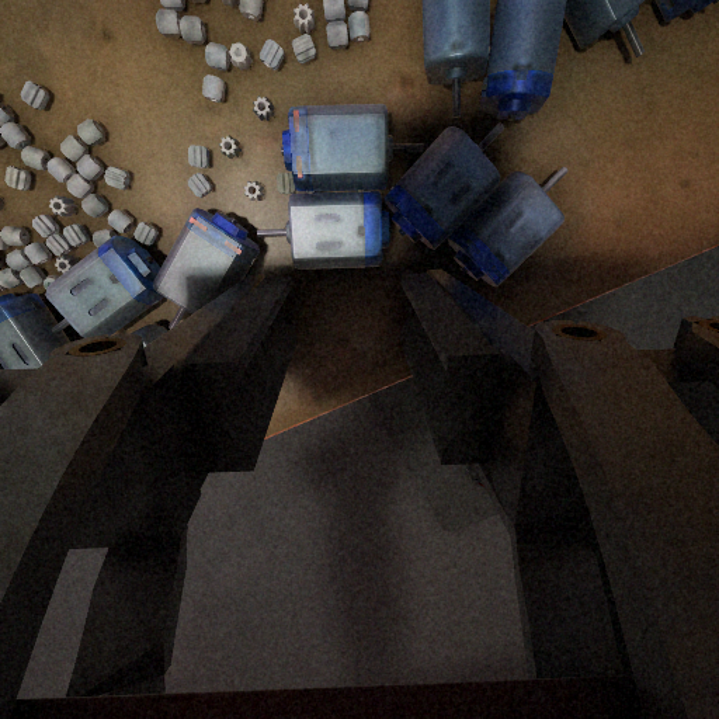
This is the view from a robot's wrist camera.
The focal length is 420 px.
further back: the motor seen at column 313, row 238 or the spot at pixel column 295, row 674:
The spot at pixel column 295, row 674
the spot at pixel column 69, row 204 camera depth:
11.4 cm
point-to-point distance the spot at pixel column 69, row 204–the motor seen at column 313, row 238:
6.9 cm
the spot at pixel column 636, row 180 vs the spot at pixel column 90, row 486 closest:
The spot at pixel column 90, row 486
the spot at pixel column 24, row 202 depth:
11.7 cm
